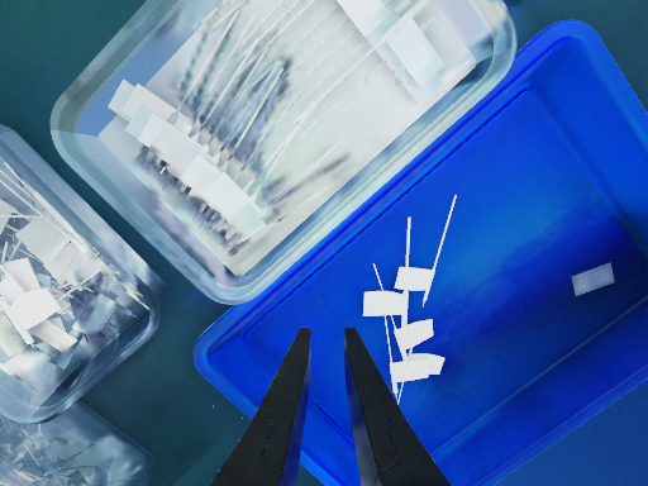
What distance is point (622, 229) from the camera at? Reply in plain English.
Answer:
Point (622, 229) sits 21.4 cm from the camera.
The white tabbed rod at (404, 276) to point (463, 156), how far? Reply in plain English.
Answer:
distance from the white tabbed rod at (404, 276) to point (463, 156) is roughly 8.9 cm
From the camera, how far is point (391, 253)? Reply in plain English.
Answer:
Measured from the camera, point (391, 253) is 21.4 cm away.
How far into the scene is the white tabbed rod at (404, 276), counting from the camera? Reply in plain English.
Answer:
The white tabbed rod at (404, 276) is at a depth of 20.9 cm.
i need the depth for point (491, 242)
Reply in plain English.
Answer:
The distance from the camera to point (491, 242) is 21.4 cm.
